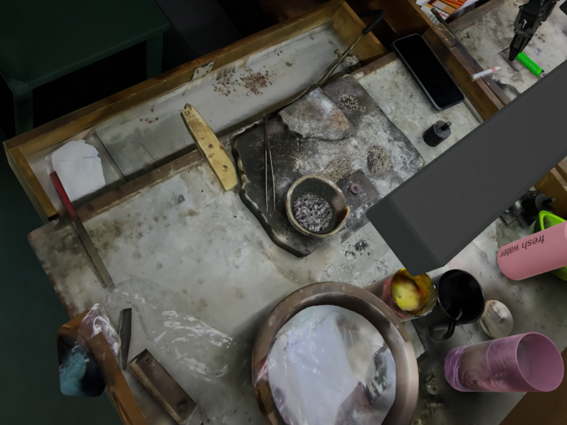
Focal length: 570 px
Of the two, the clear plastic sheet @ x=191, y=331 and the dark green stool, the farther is the dark green stool.
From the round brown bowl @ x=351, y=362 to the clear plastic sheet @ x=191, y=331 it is 8.8 in.
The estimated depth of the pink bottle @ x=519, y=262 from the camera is 37.2 in.
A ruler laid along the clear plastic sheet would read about 7.7 in.
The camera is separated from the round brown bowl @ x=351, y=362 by 30.5 in.
